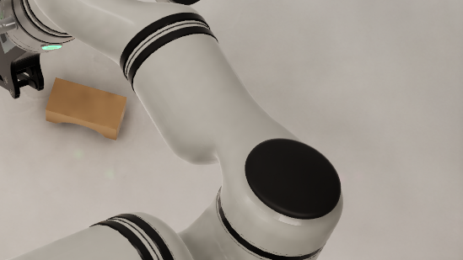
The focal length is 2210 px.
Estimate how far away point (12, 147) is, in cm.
176.4
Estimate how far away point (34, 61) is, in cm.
160.9
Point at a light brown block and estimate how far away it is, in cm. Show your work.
Location: (82, 112)
Edge pixels: (48, 98), (122, 119)
Span in the image = sqrt((122 - 48)^2 + (119 - 98)^2) = 77 px
Physical span: about 6.1 cm
Distance = focal length * physical span / span in the image = 2210 * 6.1 / 77 = 175.1 cm
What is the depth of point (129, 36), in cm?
131.4
